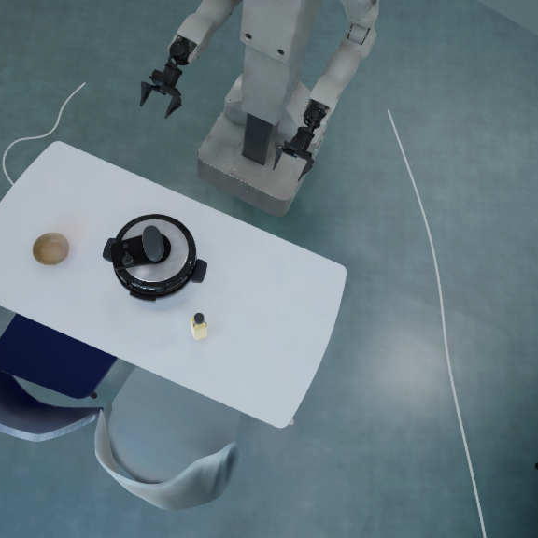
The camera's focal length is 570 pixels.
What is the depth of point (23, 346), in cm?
209.2
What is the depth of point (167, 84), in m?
1.894
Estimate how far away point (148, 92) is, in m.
1.943
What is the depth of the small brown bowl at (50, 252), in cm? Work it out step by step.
Actual size ~ 11.2 cm
Edges: (50, 232), (50, 266)
Size in pixels = 266 - 232 = 34 px
Depth = focal length * actual size / size in pixels = 570 * 11.2 / 34 = 187.8 cm
